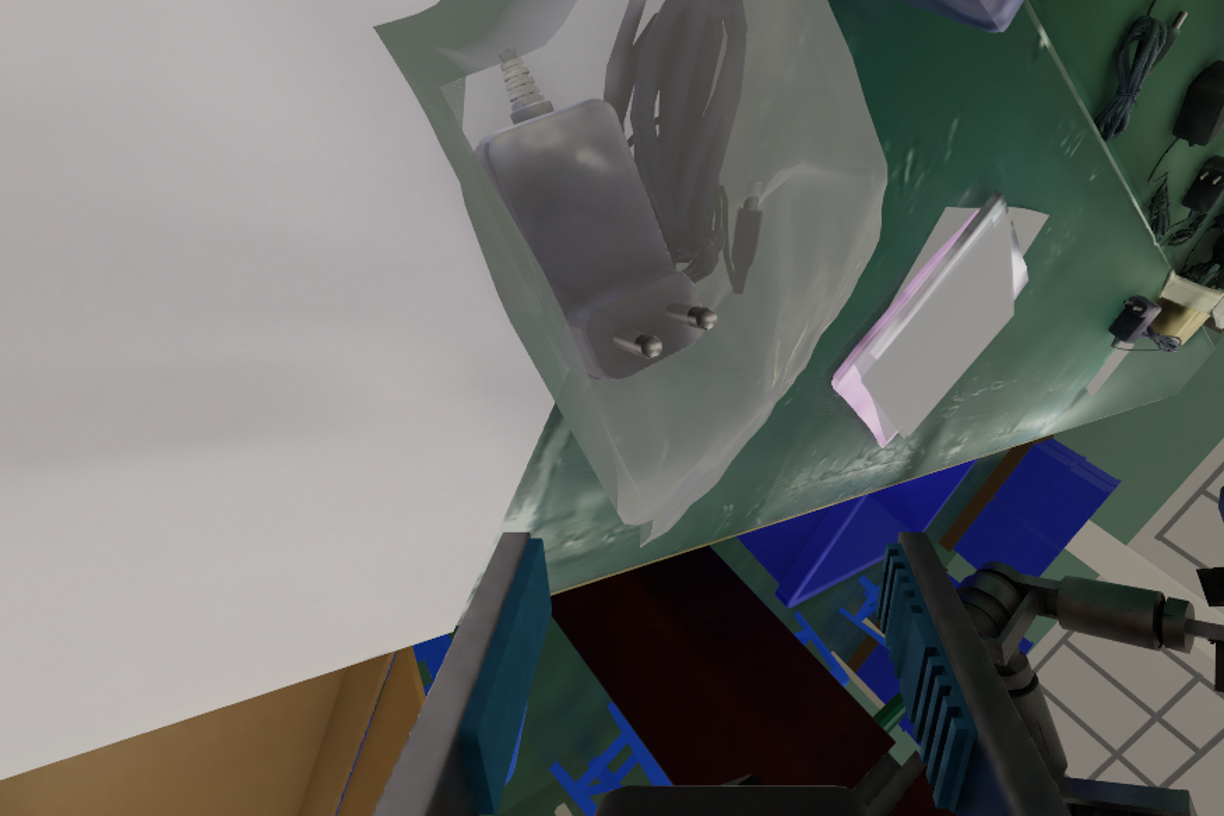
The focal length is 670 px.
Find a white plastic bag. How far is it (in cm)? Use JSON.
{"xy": [985, 284], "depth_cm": 43.1}
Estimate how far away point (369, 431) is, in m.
0.194
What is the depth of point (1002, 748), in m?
0.099
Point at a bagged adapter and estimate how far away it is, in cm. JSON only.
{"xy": [710, 185], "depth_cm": 14.5}
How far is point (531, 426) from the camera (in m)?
0.241
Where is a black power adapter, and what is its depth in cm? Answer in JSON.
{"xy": [1207, 120], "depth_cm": 59.0}
